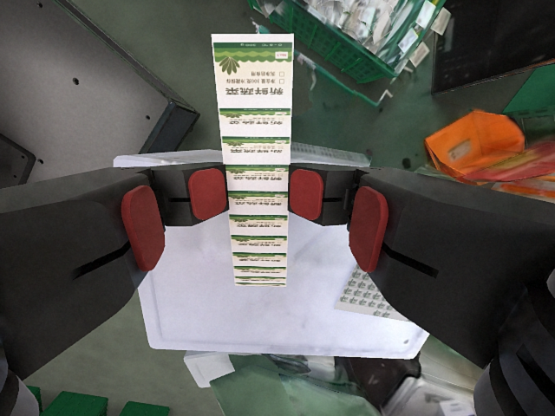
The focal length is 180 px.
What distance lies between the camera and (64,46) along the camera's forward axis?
1.143 ft

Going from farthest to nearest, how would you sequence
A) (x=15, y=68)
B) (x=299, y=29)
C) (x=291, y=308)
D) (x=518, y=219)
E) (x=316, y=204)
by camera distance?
(x=299, y=29) > (x=15, y=68) > (x=291, y=308) > (x=316, y=204) > (x=518, y=219)

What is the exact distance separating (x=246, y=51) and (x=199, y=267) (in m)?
0.30

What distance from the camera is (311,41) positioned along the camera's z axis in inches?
24.20

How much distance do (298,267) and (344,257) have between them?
0.08 metres

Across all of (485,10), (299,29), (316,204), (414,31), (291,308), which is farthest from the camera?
(485,10)

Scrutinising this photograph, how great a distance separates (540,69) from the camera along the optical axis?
728 mm

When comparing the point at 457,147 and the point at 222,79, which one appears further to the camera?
the point at 457,147

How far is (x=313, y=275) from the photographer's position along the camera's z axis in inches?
12.21

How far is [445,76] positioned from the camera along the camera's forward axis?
727 millimetres

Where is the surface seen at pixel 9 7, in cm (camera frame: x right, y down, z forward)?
(-49.7, -37.3, 32.7)

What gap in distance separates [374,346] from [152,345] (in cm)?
46.6

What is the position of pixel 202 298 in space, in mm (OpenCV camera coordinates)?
(-137, 166, 322)

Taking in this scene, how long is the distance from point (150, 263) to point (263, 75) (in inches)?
5.00

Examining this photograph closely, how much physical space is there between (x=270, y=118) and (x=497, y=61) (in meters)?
1.16

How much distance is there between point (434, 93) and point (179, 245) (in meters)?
1.09

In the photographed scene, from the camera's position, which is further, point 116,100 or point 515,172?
point 515,172

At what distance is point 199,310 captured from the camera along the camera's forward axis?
0.33 m

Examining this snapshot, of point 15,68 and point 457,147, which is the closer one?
point 15,68

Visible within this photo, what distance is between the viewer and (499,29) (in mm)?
664

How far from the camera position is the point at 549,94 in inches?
29.96

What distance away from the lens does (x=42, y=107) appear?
38.4cm

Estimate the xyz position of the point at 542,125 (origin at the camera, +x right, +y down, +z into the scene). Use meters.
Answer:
(1.041, -0.326, 0.691)
